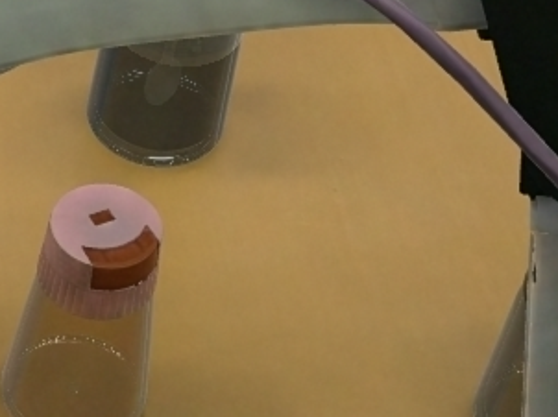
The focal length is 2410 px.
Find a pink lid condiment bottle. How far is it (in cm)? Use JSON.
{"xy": [63, 373], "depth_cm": 99.9}
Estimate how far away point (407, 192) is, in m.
1.19
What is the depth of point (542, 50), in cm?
67.8
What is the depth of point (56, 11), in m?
0.71
